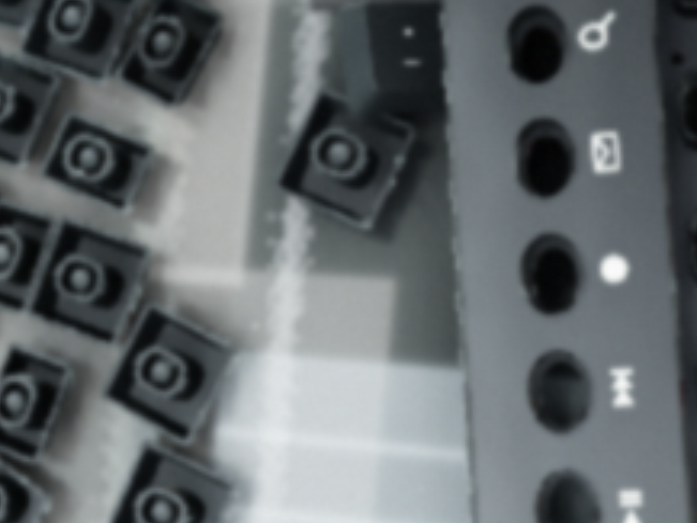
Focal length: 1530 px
What is the Euclidean distance between pixel [412, 88] and pixel [69, 46], in centimetres? Round it. Write numbers in words.
Answer:
Six centimetres
Guess how far pixel [412, 88] is from the lens. [centimetres] Round it. Write numbers in words.
Answer:
Twenty-four centimetres
Which one is closer to the lens, pixel [94, 133] or pixel [656, 277], in this image?
Answer:
Pixel [656, 277]
Compute the norm of the vector from pixel [94, 133] to pixel [653, 319]. [centimetres] Round it. Write numbers in words.
Answer:
Ten centimetres
Depth of pixel [69, 46] minus depth of pixel [653, 319], in centimetres? Round it. Write numbers in words.
Answer:
Five centimetres
For pixel [473, 210] and pixel [239, 107], which is farther from the camera?
Answer:
Pixel [239, 107]
What distance separates pixel [239, 107] from pixel [656, 277], in centimetres? Round it. Write numbers in words.
Answer:
Eight centimetres
